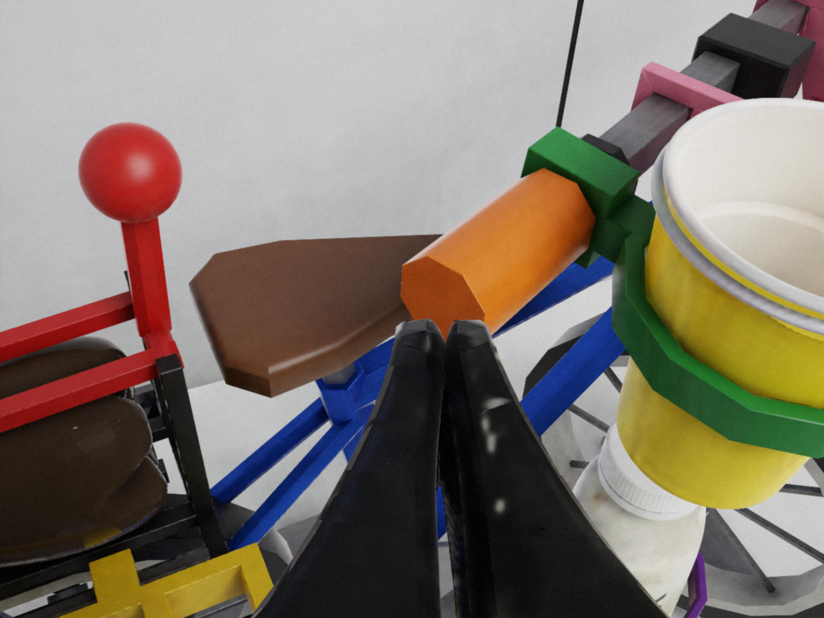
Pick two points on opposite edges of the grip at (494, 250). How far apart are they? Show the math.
True size: about 2.5 cm
Edges: (468, 215), (531, 299)
Size in pixels = sqrt((531 - 468)^2 + (299 - 215)^2) = 105 px
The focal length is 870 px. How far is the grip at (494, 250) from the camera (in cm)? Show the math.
Distance from the camera = focal length * true size / size in pixels = 870 * 2.5 / 105 = 20.7 cm
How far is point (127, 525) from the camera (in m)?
0.25
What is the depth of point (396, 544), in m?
0.09
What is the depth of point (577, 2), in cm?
48.2
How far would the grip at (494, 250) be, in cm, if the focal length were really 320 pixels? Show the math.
Distance from the camera = focal length * true size / size in pixels = 320 * 2.5 / 105 = 7.6 cm
